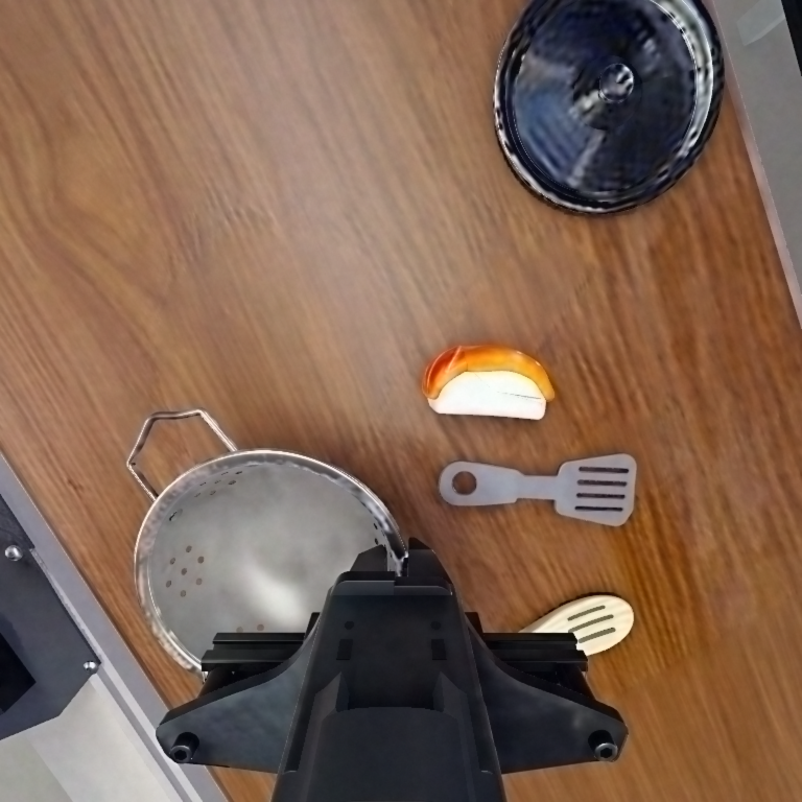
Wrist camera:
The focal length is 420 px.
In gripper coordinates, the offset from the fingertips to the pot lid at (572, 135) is 7.7 cm right, 17.1 cm up and 6.3 cm forward.
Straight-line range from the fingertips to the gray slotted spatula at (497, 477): 8.0 cm.
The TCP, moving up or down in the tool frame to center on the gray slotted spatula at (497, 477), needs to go 1.3 cm up.
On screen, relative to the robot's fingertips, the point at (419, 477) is higher.
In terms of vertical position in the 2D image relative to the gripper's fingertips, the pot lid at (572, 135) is further up.
